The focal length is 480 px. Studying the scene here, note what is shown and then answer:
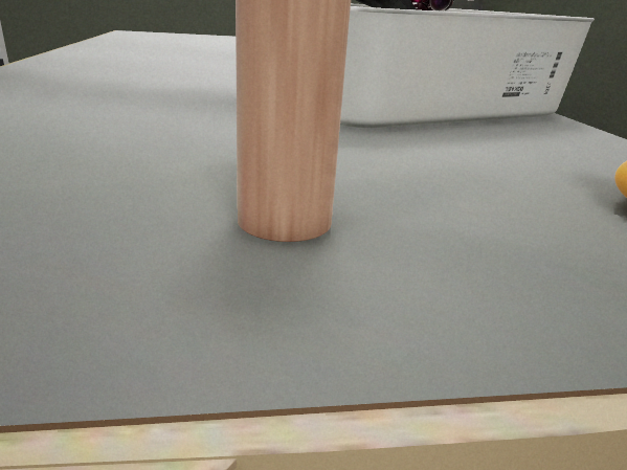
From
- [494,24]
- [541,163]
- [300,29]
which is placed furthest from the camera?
[494,24]

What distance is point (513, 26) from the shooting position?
1.327ft

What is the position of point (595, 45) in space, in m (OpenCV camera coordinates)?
(0.799, -0.537, 1.382)

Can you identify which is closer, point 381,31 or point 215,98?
point 381,31

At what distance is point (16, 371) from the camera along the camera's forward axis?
12.9cm

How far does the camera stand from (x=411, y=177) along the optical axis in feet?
0.967

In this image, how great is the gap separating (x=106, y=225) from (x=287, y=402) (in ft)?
0.421

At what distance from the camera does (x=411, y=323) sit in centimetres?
15.9

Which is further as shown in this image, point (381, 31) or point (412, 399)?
point (381, 31)

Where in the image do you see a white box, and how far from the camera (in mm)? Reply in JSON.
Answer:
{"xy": [501, 68], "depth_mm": 424}

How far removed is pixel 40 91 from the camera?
456 mm

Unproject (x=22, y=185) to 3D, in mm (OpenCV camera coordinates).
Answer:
(-148, -25, 245)

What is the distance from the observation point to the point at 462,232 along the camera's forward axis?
0.743 ft

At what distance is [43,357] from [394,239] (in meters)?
0.142

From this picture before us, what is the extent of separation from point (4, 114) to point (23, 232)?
0.227 m

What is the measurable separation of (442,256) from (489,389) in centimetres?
7.7

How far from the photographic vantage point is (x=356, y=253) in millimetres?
201

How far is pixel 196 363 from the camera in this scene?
0.136 meters

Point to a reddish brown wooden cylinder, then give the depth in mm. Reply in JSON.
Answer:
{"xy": [295, 128], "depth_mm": 185}
